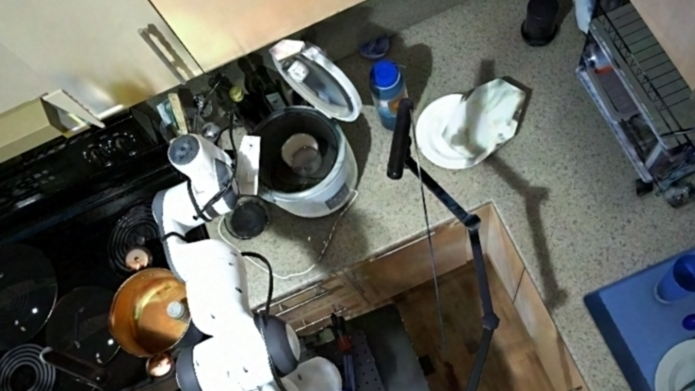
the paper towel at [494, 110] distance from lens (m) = 1.91
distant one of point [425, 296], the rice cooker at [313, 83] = point [425, 296]
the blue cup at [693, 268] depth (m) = 1.69
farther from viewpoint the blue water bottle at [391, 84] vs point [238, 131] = point [238, 131]
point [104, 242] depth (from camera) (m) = 2.01
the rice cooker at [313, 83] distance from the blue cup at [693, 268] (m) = 1.06
